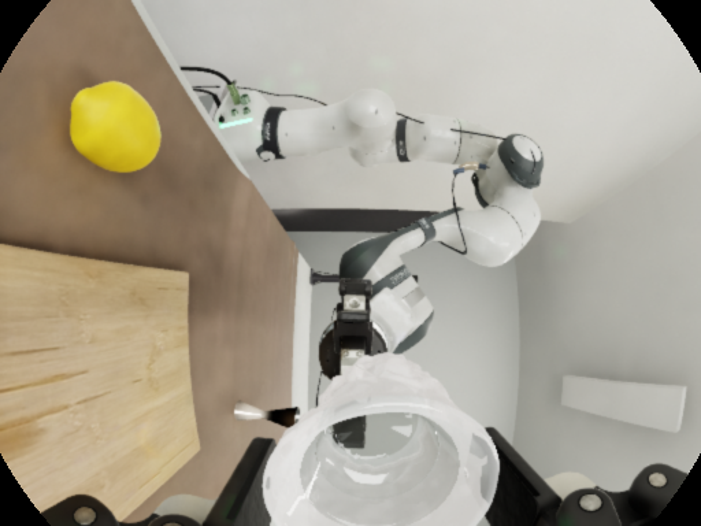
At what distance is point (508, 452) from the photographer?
4.9 cm

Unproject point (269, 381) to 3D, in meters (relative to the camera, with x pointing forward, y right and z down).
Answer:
(0.620, -0.203, 0.294)

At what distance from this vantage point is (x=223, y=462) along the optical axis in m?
0.343

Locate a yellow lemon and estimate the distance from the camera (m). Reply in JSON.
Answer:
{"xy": [121, 145], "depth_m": 0.129}

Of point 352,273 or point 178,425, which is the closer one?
point 178,425

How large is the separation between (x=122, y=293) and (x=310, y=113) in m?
0.494

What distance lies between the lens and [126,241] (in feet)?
0.653

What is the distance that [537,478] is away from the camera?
3.7 cm

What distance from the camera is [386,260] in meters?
0.408

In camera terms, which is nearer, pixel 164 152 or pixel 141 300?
pixel 141 300

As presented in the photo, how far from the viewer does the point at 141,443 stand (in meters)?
0.170

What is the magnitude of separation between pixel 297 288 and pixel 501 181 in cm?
73.5

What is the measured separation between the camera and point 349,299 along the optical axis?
207mm

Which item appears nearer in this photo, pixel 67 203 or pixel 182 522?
pixel 182 522

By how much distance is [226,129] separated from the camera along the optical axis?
50.7cm

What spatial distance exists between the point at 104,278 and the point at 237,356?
33.3 cm

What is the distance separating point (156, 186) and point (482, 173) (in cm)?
60.5

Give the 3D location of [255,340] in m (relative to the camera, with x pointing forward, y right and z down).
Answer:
(0.546, -0.203, 0.165)

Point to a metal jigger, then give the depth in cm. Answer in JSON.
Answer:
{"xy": [247, 411], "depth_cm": 42.1}
